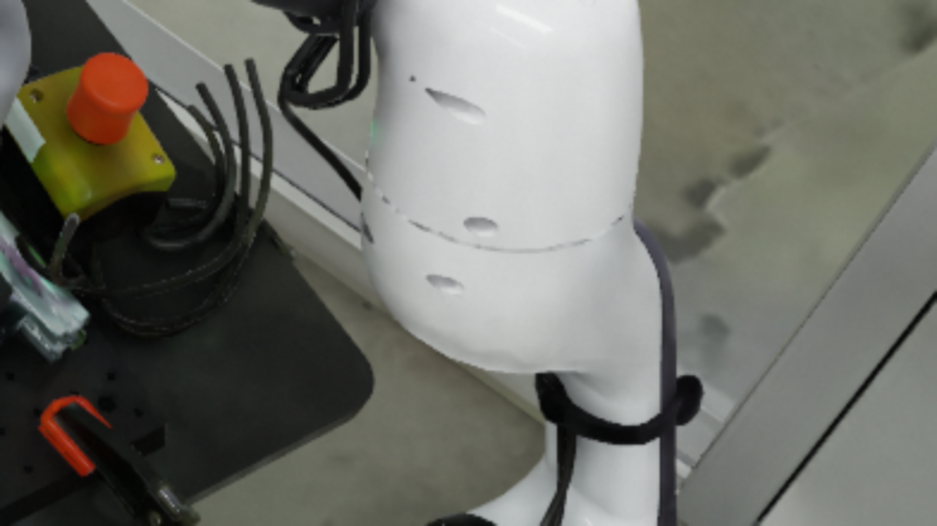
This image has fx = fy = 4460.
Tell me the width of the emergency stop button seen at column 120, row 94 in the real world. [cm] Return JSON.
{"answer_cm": 4}

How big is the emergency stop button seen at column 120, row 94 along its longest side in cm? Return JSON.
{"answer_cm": 5}

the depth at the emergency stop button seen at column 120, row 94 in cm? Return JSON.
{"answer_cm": 240}

